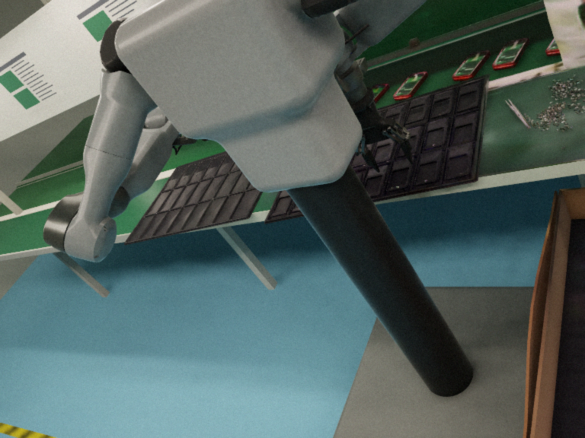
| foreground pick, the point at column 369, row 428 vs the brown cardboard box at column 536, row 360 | The brown cardboard box at column 536, row 360. |
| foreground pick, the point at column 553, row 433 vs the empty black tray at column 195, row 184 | The point at column 553, row 433. |
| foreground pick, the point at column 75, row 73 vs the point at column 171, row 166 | The point at column 75, row 73. |
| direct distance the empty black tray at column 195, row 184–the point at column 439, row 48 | 0.95m. |
